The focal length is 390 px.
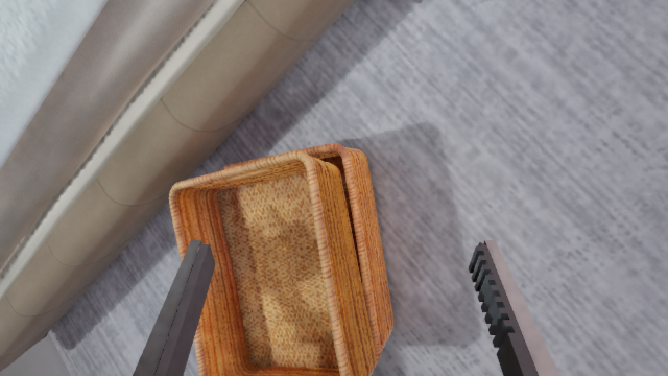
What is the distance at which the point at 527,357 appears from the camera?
0.341 feet

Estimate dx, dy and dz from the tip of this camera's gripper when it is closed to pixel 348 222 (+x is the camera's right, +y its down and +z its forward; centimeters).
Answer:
(2.1, 3.6, 52.9)

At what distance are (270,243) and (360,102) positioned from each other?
328 mm

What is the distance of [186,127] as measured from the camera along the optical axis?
2.201ft

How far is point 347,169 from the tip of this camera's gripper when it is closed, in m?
0.535

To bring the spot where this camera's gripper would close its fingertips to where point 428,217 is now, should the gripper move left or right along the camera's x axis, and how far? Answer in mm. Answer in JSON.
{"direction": "right", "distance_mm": 177}

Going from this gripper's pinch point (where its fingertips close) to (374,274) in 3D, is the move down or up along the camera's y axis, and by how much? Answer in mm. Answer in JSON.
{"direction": "down", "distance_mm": 135}

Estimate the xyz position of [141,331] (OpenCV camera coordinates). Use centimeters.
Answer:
(-55.0, 41.0, 111.5)

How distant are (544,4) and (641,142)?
10.43 inches

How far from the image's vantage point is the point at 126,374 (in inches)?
45.67

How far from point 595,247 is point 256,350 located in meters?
0.643

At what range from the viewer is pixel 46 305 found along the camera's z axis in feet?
3.027

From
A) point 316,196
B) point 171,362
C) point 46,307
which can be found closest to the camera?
point 171,362

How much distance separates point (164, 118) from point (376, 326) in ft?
1.677

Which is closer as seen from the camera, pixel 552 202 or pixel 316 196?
pixel 316 196

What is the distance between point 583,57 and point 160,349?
0.724 meters

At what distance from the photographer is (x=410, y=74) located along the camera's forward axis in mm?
734

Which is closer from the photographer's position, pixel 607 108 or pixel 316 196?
pixel 316 196

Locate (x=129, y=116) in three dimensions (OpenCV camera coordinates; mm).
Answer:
(-358, -125, 685)

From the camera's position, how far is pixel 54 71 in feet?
1.825

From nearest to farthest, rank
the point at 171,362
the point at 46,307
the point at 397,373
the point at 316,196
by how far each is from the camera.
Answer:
the point at 171,362 < the point at 316,196 < the point at 397,373 < the point at 46,307

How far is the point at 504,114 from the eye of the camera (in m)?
0.675

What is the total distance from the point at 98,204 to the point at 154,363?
2.525 feet

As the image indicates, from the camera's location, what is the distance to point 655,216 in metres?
0.602

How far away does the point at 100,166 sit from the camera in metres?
0.736

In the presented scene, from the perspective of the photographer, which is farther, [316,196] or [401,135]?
[401,135]

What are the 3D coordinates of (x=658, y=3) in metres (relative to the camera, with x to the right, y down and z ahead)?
(0.478, -0.272, 0.576)
